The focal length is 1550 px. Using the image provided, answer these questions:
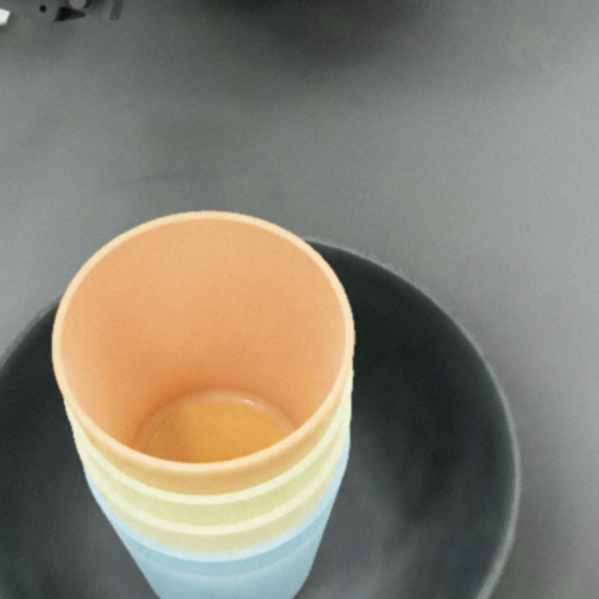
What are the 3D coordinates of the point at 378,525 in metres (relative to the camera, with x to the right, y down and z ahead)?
(0.027, 0.076, 0.523)

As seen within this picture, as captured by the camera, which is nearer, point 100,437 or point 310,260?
point 100,437

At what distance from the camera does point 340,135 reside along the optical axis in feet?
2.037

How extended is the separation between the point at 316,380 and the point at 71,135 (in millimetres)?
222

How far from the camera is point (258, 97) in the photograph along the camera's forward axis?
2.072 ft

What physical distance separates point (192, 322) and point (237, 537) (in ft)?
0.230

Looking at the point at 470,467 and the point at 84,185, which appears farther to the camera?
the point at 84,185

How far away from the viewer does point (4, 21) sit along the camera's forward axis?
2.136 ft

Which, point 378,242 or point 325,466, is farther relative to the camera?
point 378,242

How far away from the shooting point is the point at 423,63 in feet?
2.102

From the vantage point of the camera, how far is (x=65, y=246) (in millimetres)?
593

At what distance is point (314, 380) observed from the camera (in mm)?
444

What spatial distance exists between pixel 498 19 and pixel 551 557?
0.796 feet

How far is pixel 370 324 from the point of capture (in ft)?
1.729

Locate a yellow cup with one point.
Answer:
(310, 466)

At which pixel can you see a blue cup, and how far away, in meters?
(216, 582), 0.449 meters

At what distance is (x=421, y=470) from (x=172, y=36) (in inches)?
9.10

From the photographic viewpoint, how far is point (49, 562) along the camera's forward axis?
50.5 cm

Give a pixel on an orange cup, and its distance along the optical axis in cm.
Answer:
[225, 337], 46.1 cm

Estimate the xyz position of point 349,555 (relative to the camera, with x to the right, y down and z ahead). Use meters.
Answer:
(0.017, 0.086, 0.519)
